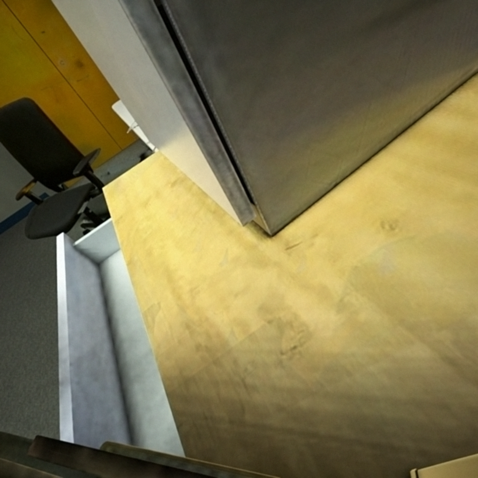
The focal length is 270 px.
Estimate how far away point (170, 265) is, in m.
0.388
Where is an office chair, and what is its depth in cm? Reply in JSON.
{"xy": [30, 121], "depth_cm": 155.6}
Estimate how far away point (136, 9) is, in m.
0.171
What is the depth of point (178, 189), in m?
0.509
